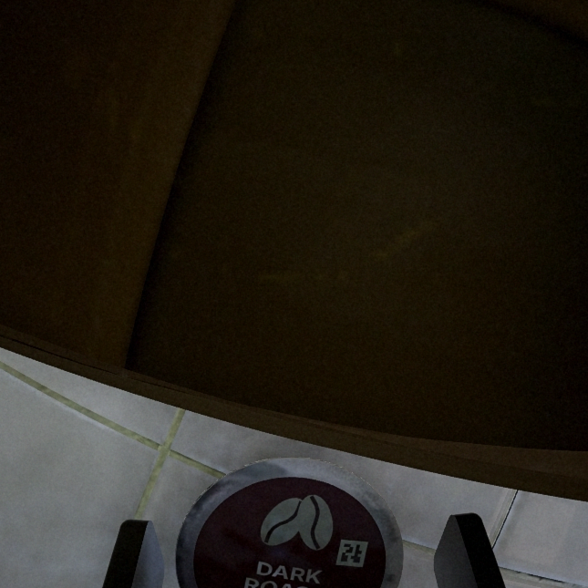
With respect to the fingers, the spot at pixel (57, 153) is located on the left.
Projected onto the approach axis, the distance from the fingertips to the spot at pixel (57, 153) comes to 0.2 in.
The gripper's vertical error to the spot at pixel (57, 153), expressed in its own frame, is 3.3 in up.
